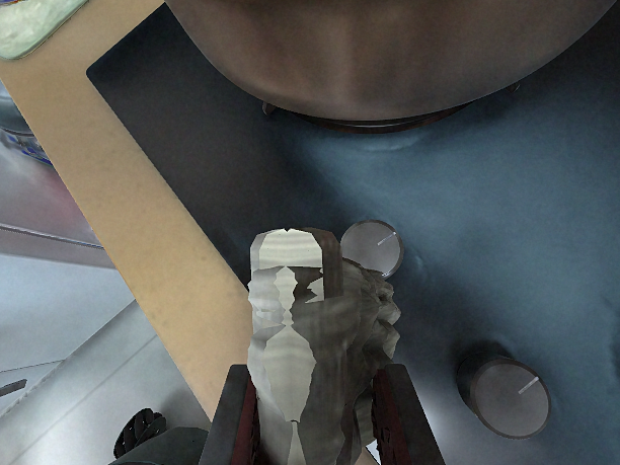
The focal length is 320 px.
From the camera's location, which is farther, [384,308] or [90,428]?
[90,428]

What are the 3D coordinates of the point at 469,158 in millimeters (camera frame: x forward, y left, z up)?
(230, -115, 53)

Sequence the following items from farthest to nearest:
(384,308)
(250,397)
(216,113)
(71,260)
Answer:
(71,260) > (216,113) > (384,308) > (250,397)

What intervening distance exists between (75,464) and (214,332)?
1.239 m

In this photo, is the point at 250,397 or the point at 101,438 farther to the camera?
the point at 101,438

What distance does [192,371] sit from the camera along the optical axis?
0.239 meters

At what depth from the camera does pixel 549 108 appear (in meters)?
0.228

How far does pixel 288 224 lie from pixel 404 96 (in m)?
0.129

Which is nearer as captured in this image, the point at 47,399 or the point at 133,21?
the point at 133,21

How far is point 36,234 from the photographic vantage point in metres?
0.723

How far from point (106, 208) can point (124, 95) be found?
4.27 inches

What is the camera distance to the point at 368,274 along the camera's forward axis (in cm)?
10.1

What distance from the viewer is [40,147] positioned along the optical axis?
0.911m

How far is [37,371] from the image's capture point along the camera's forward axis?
3.356 feet

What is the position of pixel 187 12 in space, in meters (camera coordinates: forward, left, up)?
(0.136, 0.053, 0.095)

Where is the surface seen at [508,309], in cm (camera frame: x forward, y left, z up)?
(20.5, -12.7, -4.9)

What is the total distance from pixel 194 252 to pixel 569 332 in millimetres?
266

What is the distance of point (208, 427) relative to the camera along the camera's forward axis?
0.980 meters

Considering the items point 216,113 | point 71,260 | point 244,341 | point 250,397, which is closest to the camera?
point 250,397

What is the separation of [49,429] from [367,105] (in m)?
1.477

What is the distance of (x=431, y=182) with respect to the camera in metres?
0.231

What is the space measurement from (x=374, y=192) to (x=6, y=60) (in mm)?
431

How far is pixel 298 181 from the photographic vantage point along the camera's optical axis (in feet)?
0.816
